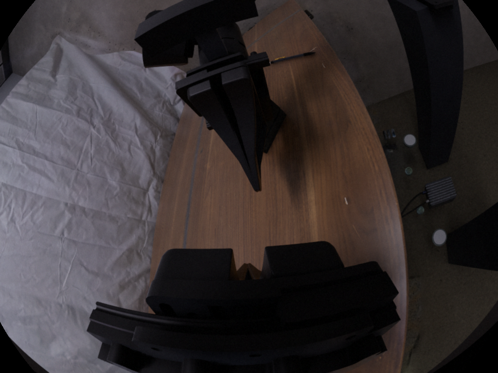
The point at (286, 137) lies roughly 247 mm from the fingertips.
The black box located at (269, 138) lies roughly 250 mm from the fingertips.
The point at (370, 158) lies roughly 197 mm from the fingertips.
The point at (248, 114) lies roughly 128 mm from the fingertips.
